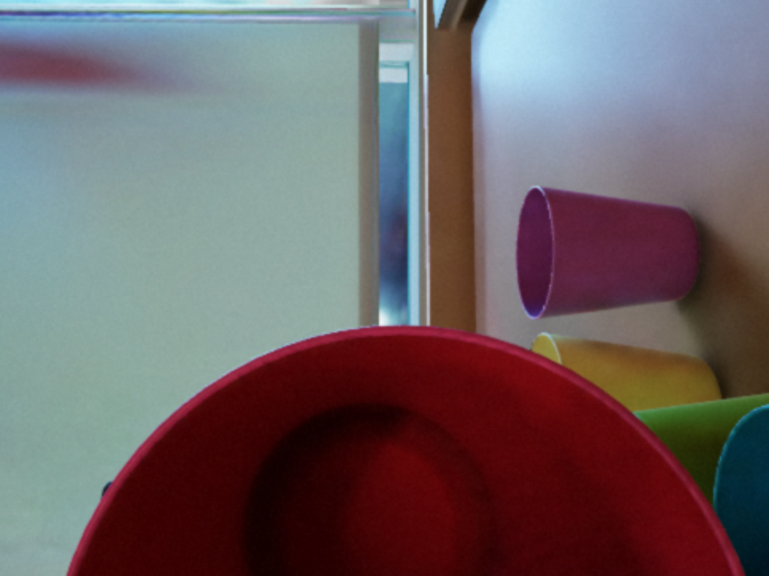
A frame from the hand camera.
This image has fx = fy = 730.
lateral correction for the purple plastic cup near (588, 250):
right
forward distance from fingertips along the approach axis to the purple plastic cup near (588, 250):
11 in
